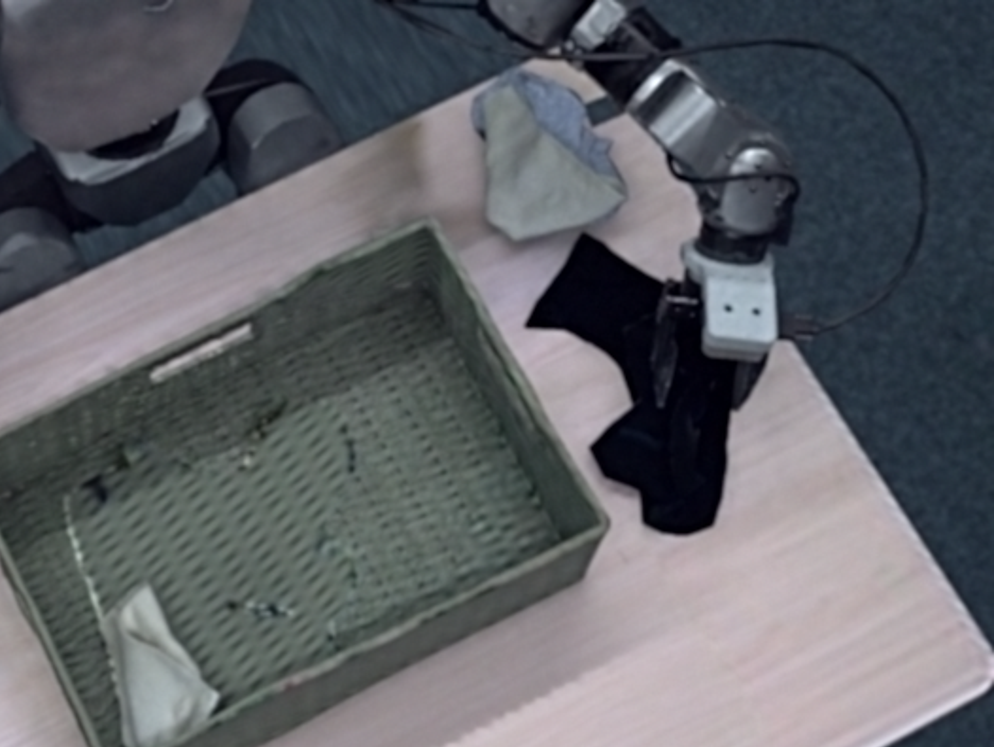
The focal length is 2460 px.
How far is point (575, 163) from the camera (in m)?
1.85
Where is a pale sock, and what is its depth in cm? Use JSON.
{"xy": [138, 657], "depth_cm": 173.7}
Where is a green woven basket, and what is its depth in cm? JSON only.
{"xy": [356, 451], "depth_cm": 181.4}
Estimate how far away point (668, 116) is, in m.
1.66
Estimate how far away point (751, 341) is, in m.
1.65
